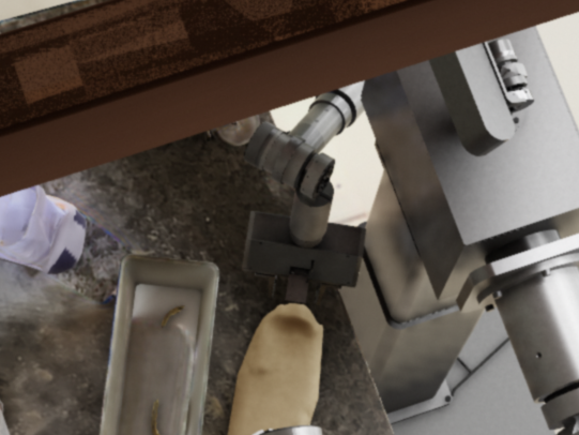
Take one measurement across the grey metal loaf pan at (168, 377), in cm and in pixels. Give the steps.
Real size ≈ 13.3 cm
Edge pixels: (108, 362), (208, 373)
Size in pixels = √((208 − 108)² + (373 − 362)²) = 101 px
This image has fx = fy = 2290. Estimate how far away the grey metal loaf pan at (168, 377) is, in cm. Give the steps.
Distance from the camera = focal length × real size ÷ size in pixels = 2290 × 13.3 ÷ 101 = 301.6 cm
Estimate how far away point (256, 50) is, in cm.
132.2
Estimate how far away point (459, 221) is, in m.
2.516
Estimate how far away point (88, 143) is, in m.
1.368
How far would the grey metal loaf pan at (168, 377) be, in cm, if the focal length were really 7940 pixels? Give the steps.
Distance from the camera = focal length × real size ÷ size in pixels = 7940 × 13.3 ÷ 101 = 1045.6 cm
